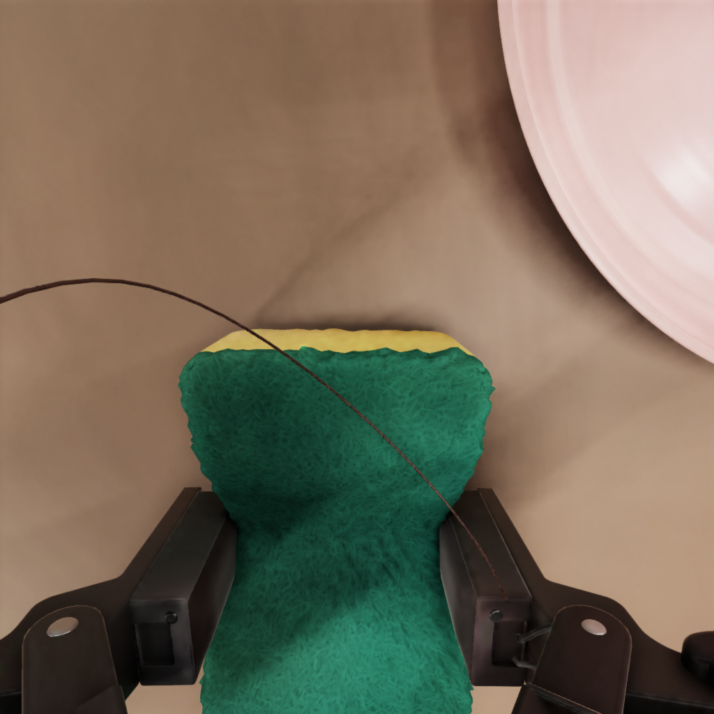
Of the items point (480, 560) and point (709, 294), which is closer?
point (480, 560)

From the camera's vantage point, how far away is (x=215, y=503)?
13.3cm

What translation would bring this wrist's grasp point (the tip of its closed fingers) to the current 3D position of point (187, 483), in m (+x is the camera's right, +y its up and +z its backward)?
(-0.047, 0.006, -0.007)

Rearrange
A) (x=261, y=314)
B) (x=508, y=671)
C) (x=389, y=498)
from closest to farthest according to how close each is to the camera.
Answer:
1. (x=508, y=671)
2. (x=389, y=498)
3. (x=261, y=314)

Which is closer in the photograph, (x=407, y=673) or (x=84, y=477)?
(x=407, y=673)

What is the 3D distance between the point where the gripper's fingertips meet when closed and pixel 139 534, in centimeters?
6.4

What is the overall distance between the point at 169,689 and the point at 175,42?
0.639 ft

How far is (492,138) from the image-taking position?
0.447 feet

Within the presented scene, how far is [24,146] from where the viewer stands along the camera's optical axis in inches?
5.43

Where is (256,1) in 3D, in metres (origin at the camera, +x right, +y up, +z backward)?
(-0.025, 0.090, -0.130)

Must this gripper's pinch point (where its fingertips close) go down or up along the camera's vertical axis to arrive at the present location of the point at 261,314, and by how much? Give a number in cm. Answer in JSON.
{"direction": "up", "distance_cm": 5.6}

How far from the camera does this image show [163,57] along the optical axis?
133 mm

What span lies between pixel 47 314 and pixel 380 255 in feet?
0.313

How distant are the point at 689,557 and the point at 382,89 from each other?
16.4 cm

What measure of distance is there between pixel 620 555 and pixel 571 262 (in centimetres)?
9.1

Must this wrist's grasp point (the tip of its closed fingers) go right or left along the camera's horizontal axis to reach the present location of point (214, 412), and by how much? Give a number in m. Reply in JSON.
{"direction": "left", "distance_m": 0.026}

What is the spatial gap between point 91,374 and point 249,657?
0.289 feet

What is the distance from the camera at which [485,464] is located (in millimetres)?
154

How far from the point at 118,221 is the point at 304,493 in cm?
8.9

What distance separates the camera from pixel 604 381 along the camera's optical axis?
14.9cm

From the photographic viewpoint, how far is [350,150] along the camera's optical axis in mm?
137

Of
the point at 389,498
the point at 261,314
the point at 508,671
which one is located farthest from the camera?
the point at 261,314

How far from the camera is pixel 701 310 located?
0.442 feet

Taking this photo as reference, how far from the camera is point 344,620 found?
12.6 cm

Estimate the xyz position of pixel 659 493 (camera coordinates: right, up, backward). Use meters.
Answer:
(0.091, -0.041, -0.155)

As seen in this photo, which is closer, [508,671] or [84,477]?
[508,671]

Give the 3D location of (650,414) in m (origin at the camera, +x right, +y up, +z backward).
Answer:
(0.085, -0.017, -0.150)
